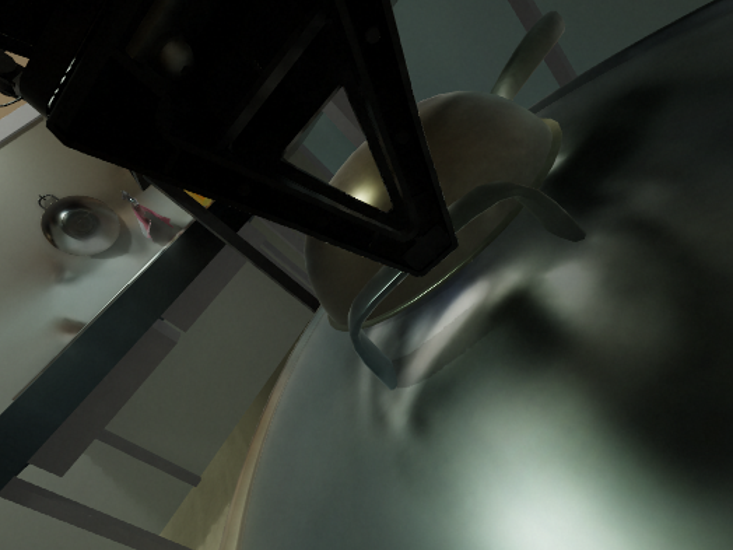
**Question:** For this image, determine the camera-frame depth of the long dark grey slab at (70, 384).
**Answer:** Approx. 85 cm

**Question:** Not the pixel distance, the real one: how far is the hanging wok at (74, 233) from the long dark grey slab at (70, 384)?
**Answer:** Approx. 77 cm

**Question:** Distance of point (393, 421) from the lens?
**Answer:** Approx. 12 cm

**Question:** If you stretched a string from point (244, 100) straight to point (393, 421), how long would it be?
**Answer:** Approx. 12 cm

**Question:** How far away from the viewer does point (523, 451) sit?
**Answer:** Approx. 8 cm

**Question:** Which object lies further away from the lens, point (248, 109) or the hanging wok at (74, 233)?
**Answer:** The hanging wok at (74, 233)

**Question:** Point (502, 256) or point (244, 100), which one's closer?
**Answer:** Point (244, 100)

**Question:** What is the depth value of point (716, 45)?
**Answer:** Approx. 14 cm

